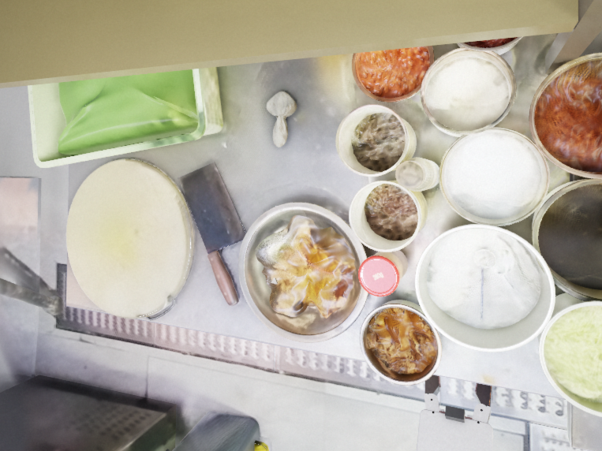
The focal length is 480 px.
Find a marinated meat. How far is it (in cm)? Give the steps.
Position in the image: (300, 264)
Opposite edges: (293, 216), (322, 315)
Apparent size = √((322 − 293)² + (315 − 216)²) = 103 px
Actual size ≈ 20.0 cm
Depth = focal length × actual size ÷ apparent size = 480 × 20.0 ÷ 103 = 93.2 cm
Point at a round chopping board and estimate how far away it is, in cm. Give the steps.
Position in the image: (129, 246)
Opposite edges: (123, 317), (137, 159)
Apparent size = √((137 − 123)² + (317 − 159)²) = 159 px
Actual size ≈ 37.9 cm
Depth = focal length × actual size ÷ apparent size = 480 × 37.9 ÷ 159 = 114.4 cm
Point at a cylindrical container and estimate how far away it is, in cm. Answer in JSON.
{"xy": [379, 225], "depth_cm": 87.2}
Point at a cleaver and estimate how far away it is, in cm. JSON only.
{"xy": [207, 190], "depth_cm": 106.1}
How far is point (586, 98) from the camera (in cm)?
72.3
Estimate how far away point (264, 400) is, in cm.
184.7
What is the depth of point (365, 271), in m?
0.79
